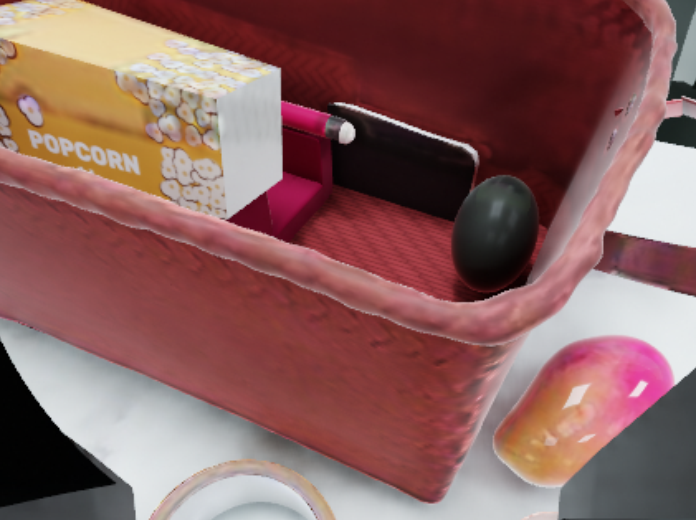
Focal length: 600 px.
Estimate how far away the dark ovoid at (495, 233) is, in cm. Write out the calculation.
Real span ≈ 7.0 cm
Edge pixels: (495, 177), (495, 292)
Span in the image = 292 - 177 = 115 px
Depth = focal length * real span / span in the image = 600 * 7.0 / 115 = 36.5 cm
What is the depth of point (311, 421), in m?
0.307
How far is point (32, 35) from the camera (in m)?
0.321
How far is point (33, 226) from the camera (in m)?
0.263
